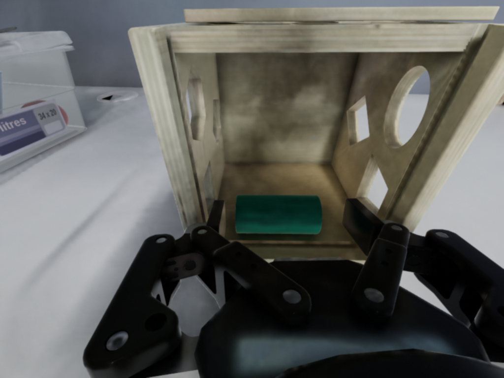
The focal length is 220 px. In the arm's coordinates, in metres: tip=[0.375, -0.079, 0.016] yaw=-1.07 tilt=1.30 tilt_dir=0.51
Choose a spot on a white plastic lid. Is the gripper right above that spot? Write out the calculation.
White plastic lid: at (30, 41)
Going straight down, the gripper lands at: (280, 221)
Offset right in the picture ≈ -0.275 m
Offset up in the picture ≈ 0.191 m
Picture right, in the arm's axes = (cos(yaw), sin(yaw)) = (cos(-1.07), sin(-1.07)) = (0.480, -0.877)
Picture up, in the arm's axes = (-sin(yaw), cos(yaw)) = (0.877, 0.480)
Move = offset right × picture right + offset up × picture up = -0.275 × (0.480, -0.877) + 0.191 × (0.877, 0.480) = (0.036, 0.333) m
New position = tip + move = (0.375, -0.079) + (0.036, 0.333) = (0.411, 0.254) m
Length of the move = √(0.036² + 0.333²) = 0.335 m
Lined up (within 0.02 m)? 0.335 ≥ 0.02, so no
